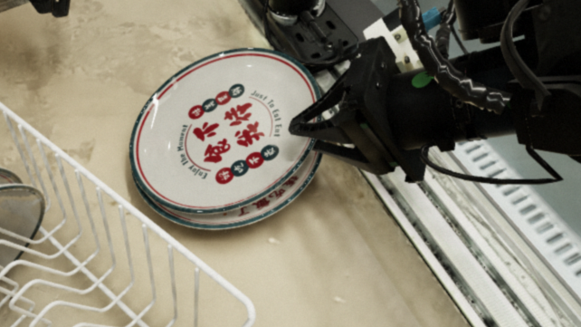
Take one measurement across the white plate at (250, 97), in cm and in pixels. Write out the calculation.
True size ≈ 19.9 cm
Edge pixels: (134, 177), (317, 85)
Size in the image = √((317 − 134)² + (177 − 85)²) = 205 px
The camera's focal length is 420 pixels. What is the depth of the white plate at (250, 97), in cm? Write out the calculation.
Distance = focal length × true size ÷ size in the image = 420 × 19.9 ÷ 205 = 40.8 cm
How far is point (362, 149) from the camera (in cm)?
31.3
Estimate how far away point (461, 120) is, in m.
0.26
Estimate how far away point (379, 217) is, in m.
0.40
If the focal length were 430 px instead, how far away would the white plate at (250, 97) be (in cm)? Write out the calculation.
Distance = focal length × true size ÷ size in the image = 430 × 19.9 ÷ 205 = 41.7 cm
